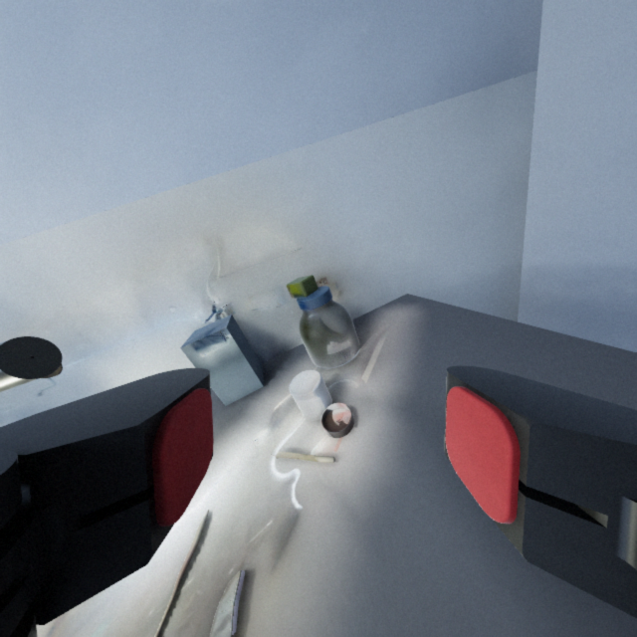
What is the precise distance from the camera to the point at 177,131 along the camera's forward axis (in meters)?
0.42

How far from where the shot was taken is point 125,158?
0.41 meters

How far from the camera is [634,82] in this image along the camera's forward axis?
483 mm

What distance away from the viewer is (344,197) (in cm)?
55.9

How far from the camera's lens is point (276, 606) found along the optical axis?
0.637 feet

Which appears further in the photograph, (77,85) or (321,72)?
(321,72)

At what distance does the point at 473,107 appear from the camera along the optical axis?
1.915 ft

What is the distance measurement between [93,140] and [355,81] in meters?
0.61

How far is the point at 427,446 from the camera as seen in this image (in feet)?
0.89

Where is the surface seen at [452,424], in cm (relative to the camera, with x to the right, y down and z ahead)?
(5.3, 4.2, 7.6)

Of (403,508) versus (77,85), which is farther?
(77,85)

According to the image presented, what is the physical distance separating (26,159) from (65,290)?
258mm

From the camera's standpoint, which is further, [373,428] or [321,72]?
[321,72]

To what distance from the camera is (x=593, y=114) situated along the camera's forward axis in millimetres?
551

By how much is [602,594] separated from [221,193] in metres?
0.65

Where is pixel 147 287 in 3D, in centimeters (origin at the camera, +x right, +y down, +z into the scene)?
(-44.3, -8.1, 49.1)

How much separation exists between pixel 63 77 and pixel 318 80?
1.670 ft
